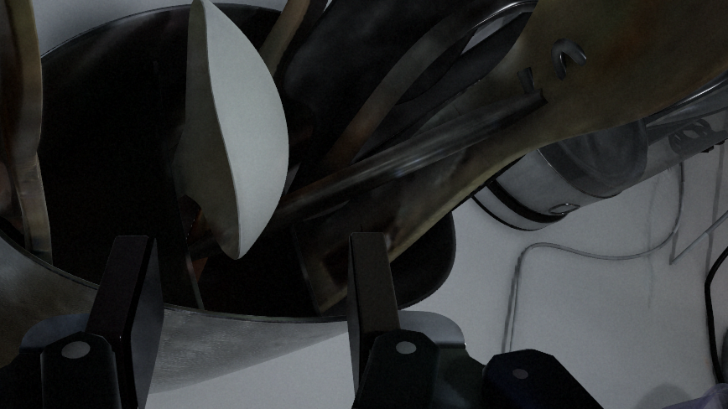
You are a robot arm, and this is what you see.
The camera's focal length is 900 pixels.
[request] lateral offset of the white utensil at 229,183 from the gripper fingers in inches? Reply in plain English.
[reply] The lateral move that lines the hand up with the white utensil at 229,183 is 0.6 inches to the left.
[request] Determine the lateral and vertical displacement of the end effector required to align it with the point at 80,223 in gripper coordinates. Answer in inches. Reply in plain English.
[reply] Aligning the claw with the point at 80,223 in the gripper frame takes 3.1 inches to the left and 2.8 inches down.
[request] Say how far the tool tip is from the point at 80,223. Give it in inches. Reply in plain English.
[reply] Distance from the fingertips to the point at 80,223: 7.3 inches.
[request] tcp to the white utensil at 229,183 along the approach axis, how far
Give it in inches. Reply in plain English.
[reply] To be level with the white utensil at 229,183, the gripper must still advance 4.1 inches.
